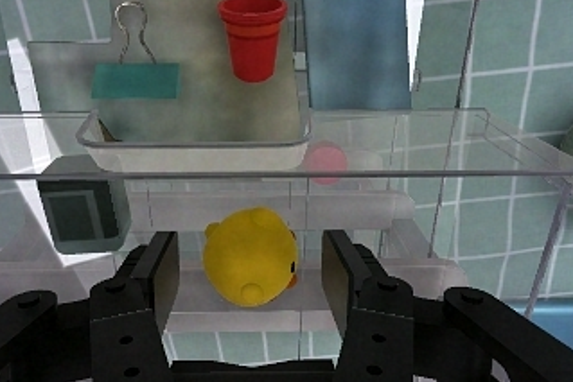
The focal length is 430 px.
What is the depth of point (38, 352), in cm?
9.7
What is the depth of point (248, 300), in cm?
13.6
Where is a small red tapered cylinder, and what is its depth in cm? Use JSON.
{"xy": [263, 29], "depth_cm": 17.1}
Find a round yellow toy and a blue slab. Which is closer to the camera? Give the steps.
Round yellow toy: pixel (252, 241), depth ≈ 14.3 cm
Blue slab: pixel (347, 20), depth ≈ 18.7 cm
Depths: 14.3 < 18.7
Closer: round yellow toy
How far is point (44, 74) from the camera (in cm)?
20.1
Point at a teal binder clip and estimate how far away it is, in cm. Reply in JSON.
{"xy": [153, 74], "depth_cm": 19.5}
